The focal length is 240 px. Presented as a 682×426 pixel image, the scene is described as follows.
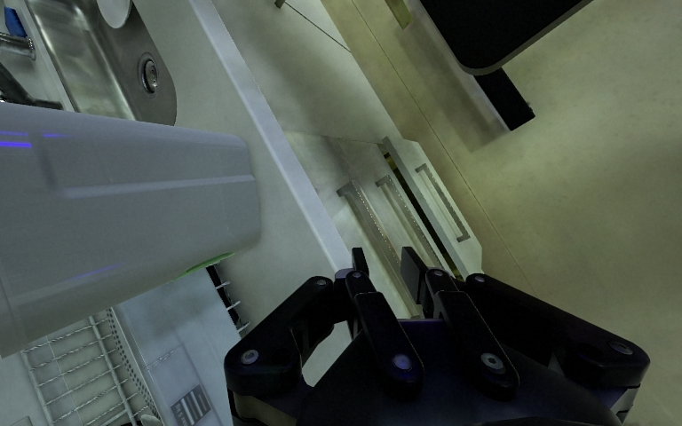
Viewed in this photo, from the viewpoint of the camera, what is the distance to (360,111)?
27.02 inches

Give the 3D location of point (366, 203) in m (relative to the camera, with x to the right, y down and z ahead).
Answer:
(0.038, -0.014, 0.356)

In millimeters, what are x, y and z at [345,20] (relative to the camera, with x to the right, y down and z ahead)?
(21, -838, 1041)

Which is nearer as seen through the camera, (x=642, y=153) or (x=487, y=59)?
(x=487, y=59)

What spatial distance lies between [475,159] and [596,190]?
0.354 meters

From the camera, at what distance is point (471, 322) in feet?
0.273

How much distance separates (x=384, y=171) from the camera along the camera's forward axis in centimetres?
58.6

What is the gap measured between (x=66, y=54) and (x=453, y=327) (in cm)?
108.0

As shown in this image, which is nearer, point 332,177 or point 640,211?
point 332,177

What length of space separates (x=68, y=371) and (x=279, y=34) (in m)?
0.810

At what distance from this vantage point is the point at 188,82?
1.068ft

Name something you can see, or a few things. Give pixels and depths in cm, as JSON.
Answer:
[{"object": "blue sponge", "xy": [12, 17], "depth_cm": 64.0}, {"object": "kitchen drawer", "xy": [366, 159], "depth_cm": 53.4}]

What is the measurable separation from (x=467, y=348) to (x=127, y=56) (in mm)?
1013

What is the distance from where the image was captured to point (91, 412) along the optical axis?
47.8cm

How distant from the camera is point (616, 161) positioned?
712 millimetres

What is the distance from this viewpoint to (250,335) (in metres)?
0.084

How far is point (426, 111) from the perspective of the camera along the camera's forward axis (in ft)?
3.110
